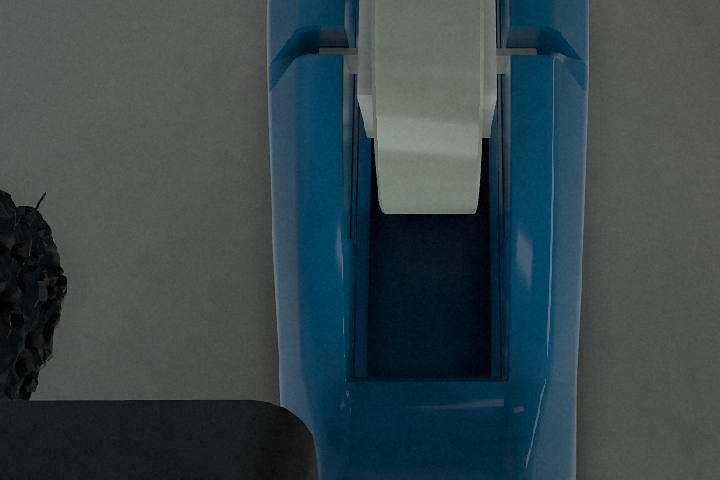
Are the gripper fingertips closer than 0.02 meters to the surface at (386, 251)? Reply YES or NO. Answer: NO
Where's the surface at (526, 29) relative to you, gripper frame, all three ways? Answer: right by 0.018 meters, up by 0.024 meters, forward by 0.022 meters
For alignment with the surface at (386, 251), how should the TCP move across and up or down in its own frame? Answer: left by 0.004 meters, down by 0.020 meters
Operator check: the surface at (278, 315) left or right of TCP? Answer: left
